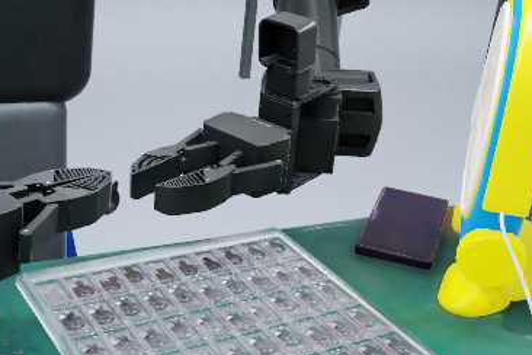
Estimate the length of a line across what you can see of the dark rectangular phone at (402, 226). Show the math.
Actual size ≈ 7.8 cm
Edge pixels: (368, 218), (438, 236)
Size in the image = √((438 - 368)² + (236 - 218)²) = 72 px
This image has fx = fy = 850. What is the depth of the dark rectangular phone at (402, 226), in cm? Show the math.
Distance = focal length · actual size / size in the image = 850 · 7.8 / 72 = 92.1 cm
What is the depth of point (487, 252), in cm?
75.2
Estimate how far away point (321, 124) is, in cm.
86.6
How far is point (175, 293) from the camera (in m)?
0.781
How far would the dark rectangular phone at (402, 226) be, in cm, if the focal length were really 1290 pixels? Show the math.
Distance = focal length · actual size / size in the image = 1290 · 7.8 / 72 = 139.8 cm
